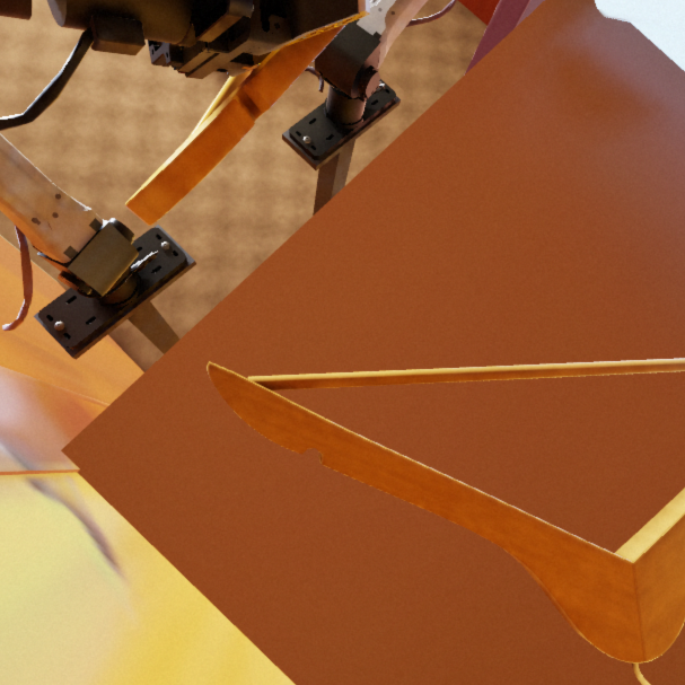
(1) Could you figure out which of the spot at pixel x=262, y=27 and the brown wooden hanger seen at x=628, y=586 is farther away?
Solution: The brown wooden hanger seen at x=628, y=586
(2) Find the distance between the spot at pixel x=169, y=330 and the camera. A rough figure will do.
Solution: About 80 centimeters
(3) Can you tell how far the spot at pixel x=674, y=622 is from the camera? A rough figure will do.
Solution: About 23 centimeters
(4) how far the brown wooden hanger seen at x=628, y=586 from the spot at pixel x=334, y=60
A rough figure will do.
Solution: About 66 centimeters
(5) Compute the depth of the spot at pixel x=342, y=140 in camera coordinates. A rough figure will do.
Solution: About 73 centimeters
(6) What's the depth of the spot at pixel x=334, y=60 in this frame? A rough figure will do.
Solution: About 61 centimeters
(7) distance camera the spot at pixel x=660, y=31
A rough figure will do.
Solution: About 34 centimeters
